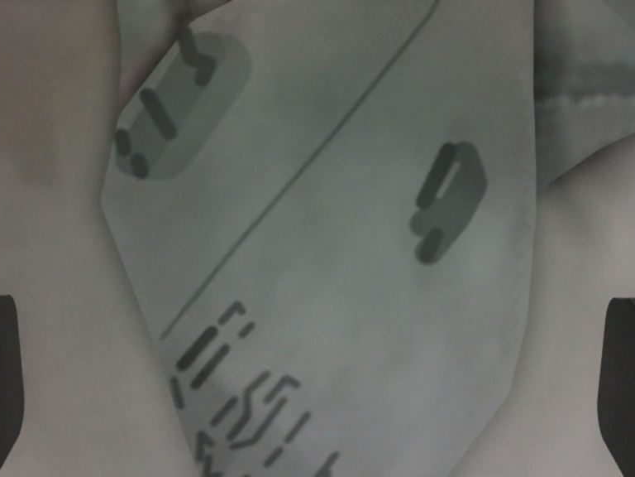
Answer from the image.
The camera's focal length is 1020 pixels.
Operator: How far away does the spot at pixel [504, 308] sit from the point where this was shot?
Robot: 6.8 inches
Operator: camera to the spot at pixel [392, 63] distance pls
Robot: 6.3 inches
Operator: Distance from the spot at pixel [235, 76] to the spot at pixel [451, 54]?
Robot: 1.4 inches
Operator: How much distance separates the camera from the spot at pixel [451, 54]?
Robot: 6.3 inches
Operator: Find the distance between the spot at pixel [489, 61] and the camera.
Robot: 6.3 inches
